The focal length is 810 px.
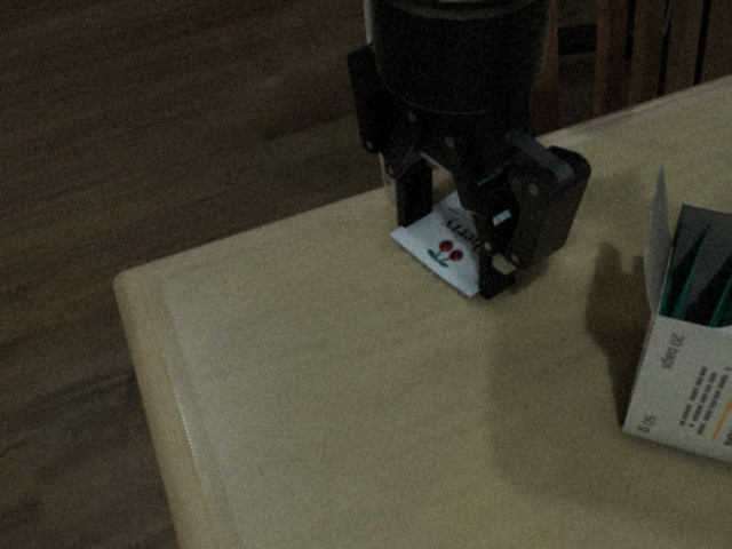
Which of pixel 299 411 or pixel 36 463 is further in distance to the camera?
pixel 36 463

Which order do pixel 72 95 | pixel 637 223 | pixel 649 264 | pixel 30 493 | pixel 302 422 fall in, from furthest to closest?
1. pixel 72 95
2. pixel 30 493
3. pixel 637 223
4. pixel 302 422
5. pixel 649 264

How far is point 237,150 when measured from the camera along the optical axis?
5.671 feet

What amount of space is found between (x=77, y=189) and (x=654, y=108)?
4.569 feet

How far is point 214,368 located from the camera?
0.41 metres

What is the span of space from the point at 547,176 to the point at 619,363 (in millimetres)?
115

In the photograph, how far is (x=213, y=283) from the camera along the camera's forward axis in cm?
45.3

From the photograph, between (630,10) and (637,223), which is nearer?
(637,223)

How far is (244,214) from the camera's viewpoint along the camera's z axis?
159.3 centimetres

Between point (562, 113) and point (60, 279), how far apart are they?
1.08 meters

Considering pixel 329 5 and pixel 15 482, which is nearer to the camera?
pixel 15 482

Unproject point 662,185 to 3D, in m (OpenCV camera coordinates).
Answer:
(0.122, -0.037, 0.334)

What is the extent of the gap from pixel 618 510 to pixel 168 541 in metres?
0.93

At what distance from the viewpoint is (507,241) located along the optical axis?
387 mm

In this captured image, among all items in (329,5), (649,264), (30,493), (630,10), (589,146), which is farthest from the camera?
(329,5)

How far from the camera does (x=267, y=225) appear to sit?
484mm

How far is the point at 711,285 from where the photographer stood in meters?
0.38

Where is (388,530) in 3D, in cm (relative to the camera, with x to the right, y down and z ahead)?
(1.0, 11.0, 34.9)

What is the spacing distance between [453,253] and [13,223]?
1.40 m

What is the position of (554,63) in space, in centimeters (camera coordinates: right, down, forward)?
(13.1, -14.7, 56.2)

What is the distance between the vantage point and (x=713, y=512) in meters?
0.34

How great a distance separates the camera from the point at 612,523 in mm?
344

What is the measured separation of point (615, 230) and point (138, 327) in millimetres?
270
